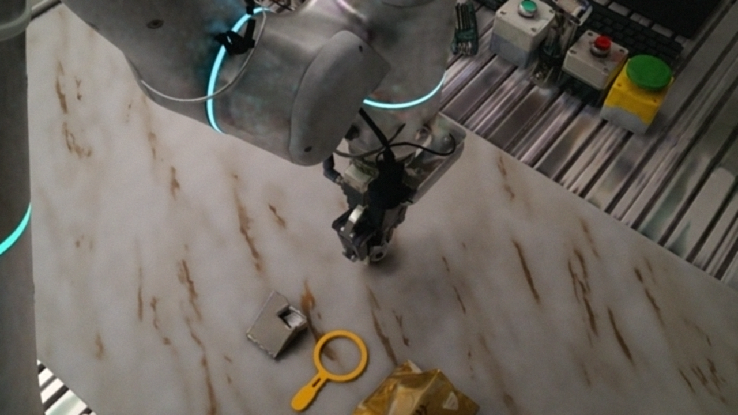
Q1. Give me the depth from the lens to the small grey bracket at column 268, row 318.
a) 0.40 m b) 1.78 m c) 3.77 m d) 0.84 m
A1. d

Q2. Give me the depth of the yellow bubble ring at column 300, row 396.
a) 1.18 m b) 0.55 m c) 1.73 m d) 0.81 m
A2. d

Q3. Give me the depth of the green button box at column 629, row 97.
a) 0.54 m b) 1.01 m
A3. b

